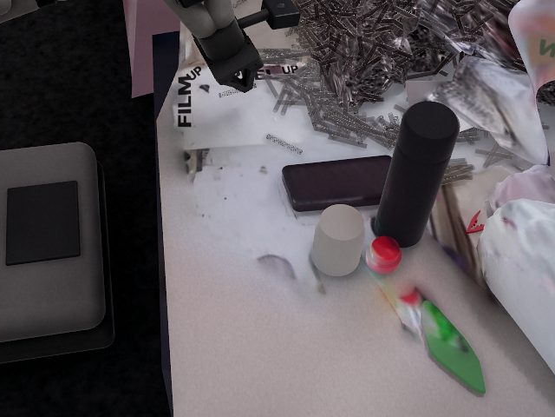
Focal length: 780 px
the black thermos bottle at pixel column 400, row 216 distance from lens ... 97.1 centimeters
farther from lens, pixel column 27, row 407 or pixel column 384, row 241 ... pixel column 27, row 407
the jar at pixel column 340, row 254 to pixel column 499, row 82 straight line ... 39.0 centimeters
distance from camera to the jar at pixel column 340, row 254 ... 94.8 centimeters
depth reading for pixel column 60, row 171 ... 173.9 centimeters
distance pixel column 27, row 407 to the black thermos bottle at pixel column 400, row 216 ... 102.2 centimeters
